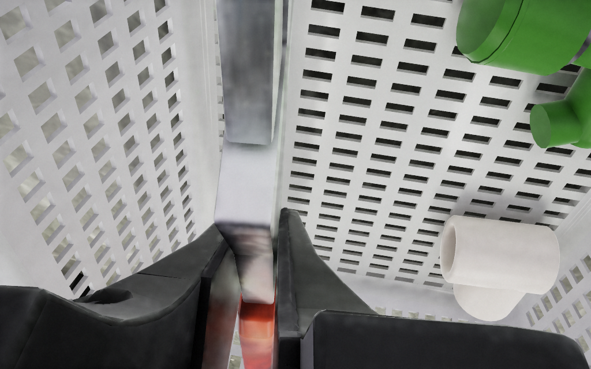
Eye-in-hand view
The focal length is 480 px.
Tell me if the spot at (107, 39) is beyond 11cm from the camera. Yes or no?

Yes

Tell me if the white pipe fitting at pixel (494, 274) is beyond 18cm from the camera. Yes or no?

Yes

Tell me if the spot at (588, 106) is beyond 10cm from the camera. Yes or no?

Yes

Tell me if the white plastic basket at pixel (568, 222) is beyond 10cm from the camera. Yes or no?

Yes

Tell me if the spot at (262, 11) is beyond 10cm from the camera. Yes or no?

No

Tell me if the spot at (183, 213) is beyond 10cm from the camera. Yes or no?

Yes

